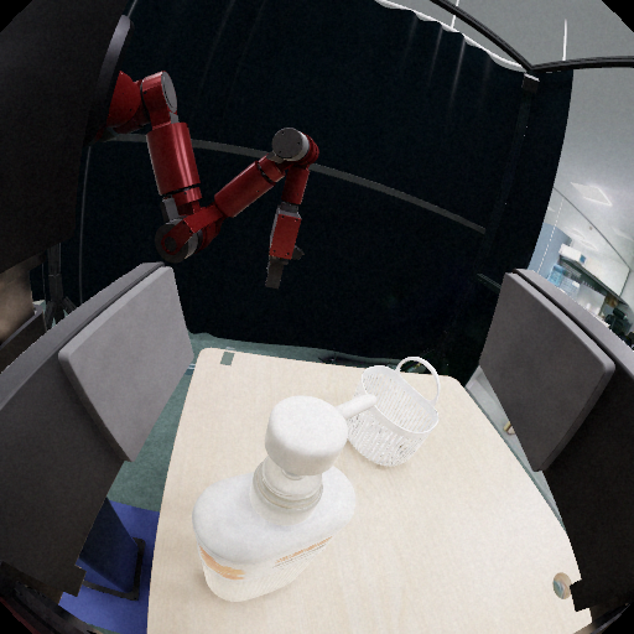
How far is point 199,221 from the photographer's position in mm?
488

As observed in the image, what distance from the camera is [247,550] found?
0.107 metres

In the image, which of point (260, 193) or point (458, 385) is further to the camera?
point (458, 385)

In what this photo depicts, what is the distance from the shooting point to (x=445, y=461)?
414 millimetres

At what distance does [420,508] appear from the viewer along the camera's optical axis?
323 mm

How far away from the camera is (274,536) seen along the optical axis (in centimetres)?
11.5

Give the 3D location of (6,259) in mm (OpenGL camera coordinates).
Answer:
(-275, 51, -151)

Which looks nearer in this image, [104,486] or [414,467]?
[104,486]

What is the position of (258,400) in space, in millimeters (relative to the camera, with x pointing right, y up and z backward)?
(-94, -133, -448)

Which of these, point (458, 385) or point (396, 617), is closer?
point (396, 617)

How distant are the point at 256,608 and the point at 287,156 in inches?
23.79

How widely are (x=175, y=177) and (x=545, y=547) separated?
0.887 metres

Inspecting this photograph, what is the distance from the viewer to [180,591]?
16.6 cm

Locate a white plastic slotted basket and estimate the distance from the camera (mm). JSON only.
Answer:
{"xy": [386, 421], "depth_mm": 345}

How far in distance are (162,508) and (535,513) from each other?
0.554 meters

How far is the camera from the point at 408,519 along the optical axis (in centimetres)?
30.5

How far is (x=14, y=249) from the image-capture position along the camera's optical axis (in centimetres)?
15.9

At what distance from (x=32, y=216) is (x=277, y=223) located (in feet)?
1.340
